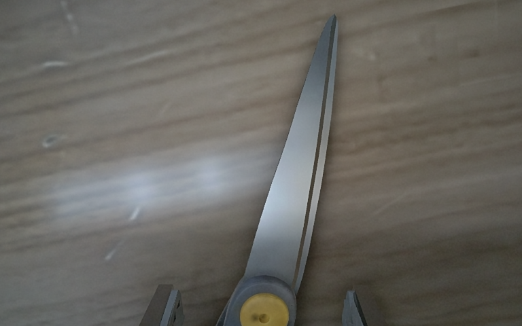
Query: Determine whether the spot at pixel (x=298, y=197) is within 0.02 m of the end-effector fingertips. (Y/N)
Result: N.
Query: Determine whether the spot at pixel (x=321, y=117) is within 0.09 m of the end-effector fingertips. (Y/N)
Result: Y.
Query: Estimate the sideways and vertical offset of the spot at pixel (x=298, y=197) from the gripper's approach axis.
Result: Right: 0.011 m and up: 0.032 m.
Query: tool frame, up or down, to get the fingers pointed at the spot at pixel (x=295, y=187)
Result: Up.
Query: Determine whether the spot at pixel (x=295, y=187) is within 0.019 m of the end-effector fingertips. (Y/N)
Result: N.
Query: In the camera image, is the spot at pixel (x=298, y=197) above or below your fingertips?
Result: Above.
